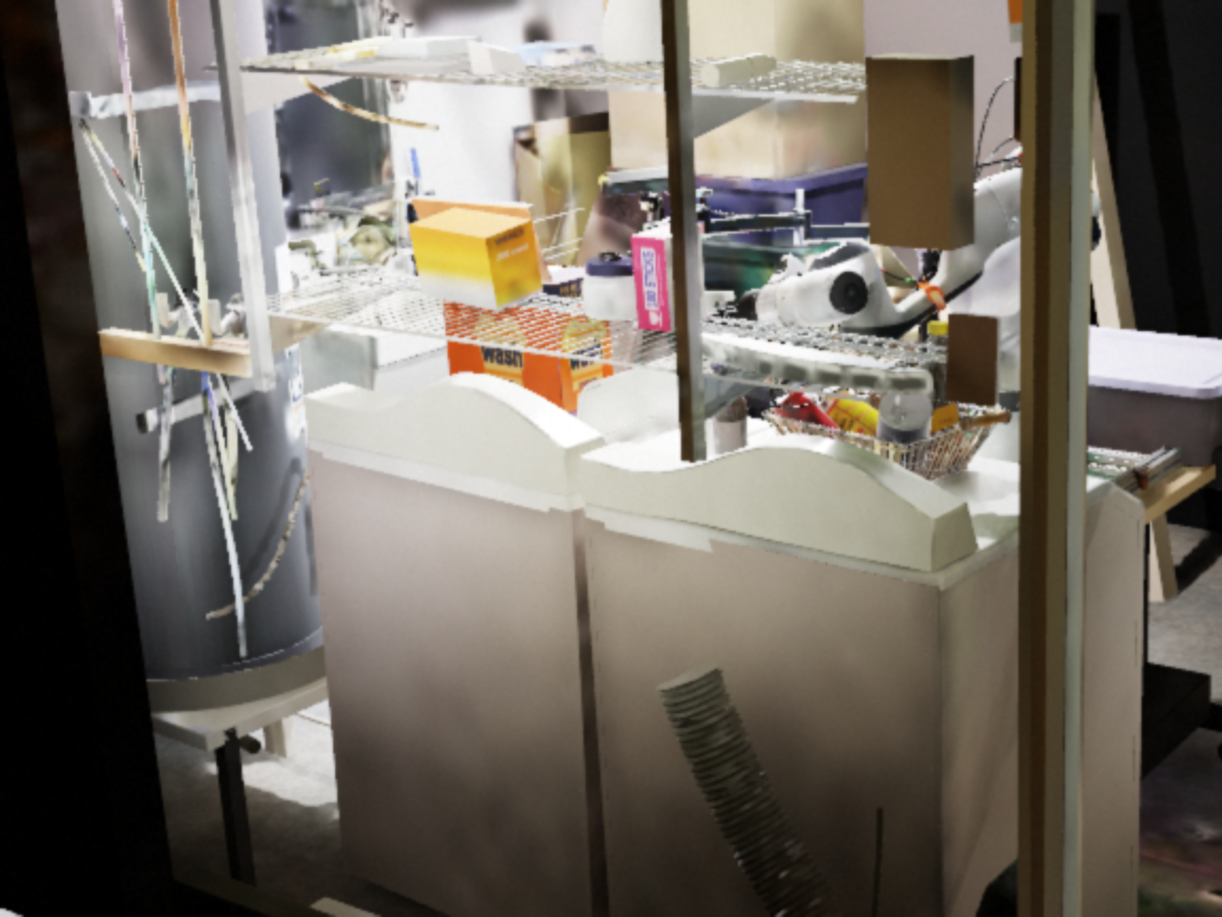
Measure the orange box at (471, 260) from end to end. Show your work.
Real size ≈ 20.7 cm
Endpoints: (415, 269), (536, 250)
Apparent size = √((536 − 415)² + (269 − 250)²) = 122 px
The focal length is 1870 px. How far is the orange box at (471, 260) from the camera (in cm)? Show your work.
Depth = focal length × real size / apparent size = 1870 × 20.7 / 122 = 317.3 cm
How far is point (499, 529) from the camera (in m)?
3.164
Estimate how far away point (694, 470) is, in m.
2.851
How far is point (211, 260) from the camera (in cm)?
335.4
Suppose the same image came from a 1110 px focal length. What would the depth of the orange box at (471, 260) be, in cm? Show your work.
Depth = focal length × real size / apparent size = 1110 × 20.7 / 122 = 188.3 cm
